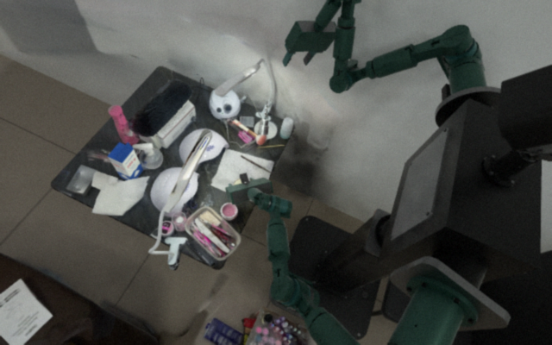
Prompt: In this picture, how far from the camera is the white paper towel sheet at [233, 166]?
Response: ~1334 mm

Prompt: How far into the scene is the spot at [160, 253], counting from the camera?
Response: ~1057 mm

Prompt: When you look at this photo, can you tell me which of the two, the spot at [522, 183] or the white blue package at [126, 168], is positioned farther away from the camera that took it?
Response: the white blue package at [126, 168]

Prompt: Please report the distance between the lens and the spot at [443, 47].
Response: ~849 mm

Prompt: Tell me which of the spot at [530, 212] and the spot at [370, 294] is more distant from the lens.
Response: the spot at [370, 294]

